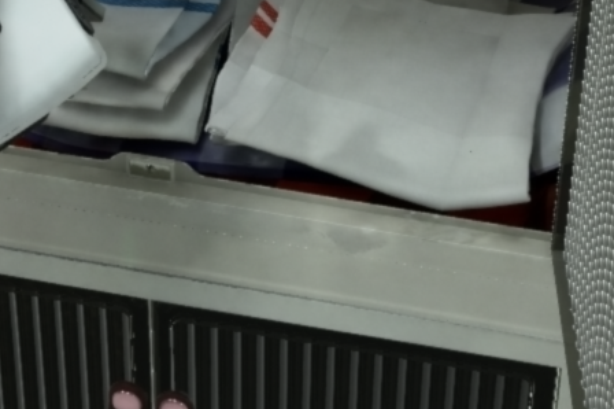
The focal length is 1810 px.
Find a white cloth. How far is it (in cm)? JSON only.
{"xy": [415, 62], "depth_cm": 87.5}
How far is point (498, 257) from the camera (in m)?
0.80
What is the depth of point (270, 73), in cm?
85.0
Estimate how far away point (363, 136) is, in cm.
83.1
